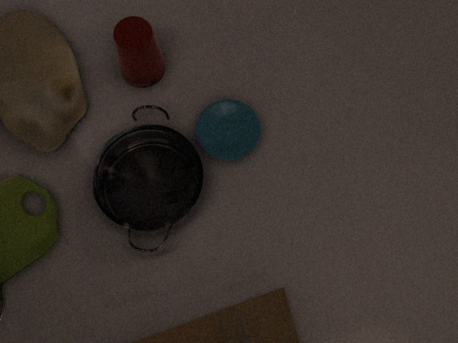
Need depth of the blue saucer from the camera. Round it.
=> 62 centimetres
I'm wondering whether the blue saucer is less wide than 10 centimetres. Reply YES or NO.
=> YES
How wide does the red tapered container measure? Round it.
=> 4 centimetres
How wide is the silver metal pot located at 168,167 where the fingers would close on it? Round it.
=> 10 centimetres
